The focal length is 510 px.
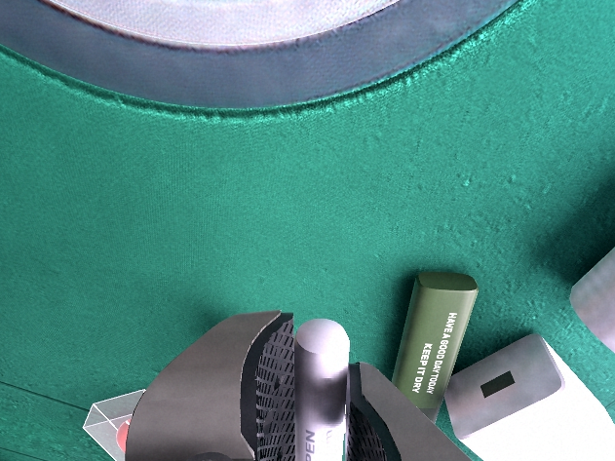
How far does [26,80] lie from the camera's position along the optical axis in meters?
0.155

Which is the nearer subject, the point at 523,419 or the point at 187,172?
the point at 187,172

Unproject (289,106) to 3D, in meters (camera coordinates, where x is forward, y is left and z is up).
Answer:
(0.159, 0.005, 0.038)

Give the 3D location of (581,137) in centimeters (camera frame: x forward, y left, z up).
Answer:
(16.5, -8.8, 3.0)

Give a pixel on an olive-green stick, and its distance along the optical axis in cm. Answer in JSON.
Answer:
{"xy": [428, 323], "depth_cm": 19.3}

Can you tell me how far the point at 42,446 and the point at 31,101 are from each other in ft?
0.592

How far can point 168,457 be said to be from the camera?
0.256 ft

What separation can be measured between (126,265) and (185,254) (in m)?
0.024

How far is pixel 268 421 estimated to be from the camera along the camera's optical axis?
0.311 ft

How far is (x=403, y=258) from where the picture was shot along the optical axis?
0.191 meters

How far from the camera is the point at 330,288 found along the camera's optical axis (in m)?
0.198

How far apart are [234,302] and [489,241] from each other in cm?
10.0

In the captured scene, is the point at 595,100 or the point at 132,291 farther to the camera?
the point at 132,291

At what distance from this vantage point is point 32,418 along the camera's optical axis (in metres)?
0.241

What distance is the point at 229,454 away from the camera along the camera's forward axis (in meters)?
0.078

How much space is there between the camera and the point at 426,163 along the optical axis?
6.68 inches

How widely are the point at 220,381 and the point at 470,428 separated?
154 mm
